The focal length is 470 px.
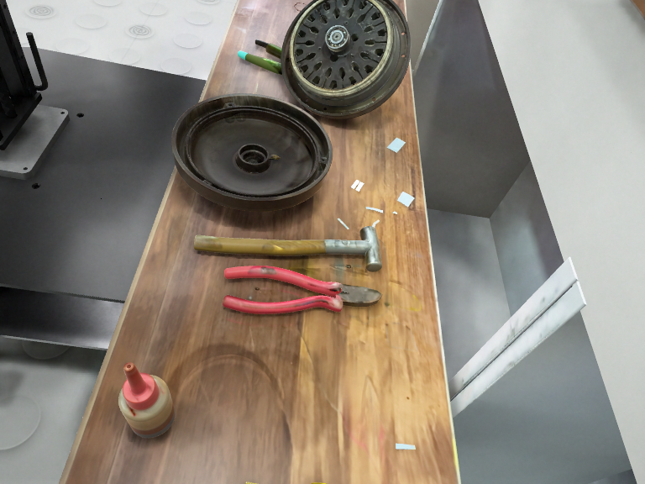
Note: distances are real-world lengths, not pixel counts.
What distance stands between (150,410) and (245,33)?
2.344 feet

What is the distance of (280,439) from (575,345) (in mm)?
281

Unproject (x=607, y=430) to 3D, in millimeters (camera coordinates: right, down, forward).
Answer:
(357, 236, 587)

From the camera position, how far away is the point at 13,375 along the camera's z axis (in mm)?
870

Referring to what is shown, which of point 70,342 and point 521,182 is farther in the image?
point 521,182

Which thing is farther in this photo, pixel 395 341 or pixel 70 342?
pixel 70 342

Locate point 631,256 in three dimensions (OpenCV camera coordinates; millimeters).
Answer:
(215, 10, 325)

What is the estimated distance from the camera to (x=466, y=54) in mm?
953

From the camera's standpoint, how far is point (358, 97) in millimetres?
709

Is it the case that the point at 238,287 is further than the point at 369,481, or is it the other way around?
the point at 238,287

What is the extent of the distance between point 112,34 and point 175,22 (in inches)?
9.07

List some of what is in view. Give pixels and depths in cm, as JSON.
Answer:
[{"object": "hammer", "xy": [372, 240], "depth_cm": 58.6}, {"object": "fan motor", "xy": [355, 49], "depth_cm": 69.9}, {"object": "green handled pliers", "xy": [243, 55], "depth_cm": 79.8}, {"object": "black round metal housing", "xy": [238, 176], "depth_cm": 60.4}, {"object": "red handled pliers", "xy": [338, 289], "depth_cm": 53.6}, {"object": "glue bottle", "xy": [156, 421], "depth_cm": 38.9}]

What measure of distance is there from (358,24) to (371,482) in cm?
60.9

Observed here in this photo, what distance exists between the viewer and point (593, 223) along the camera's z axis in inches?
14.57

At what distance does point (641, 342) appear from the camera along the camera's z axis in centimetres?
30.6

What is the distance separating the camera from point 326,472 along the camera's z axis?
0.430 metres

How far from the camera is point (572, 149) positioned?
1.354 ft

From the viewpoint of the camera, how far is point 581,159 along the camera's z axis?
0.398m
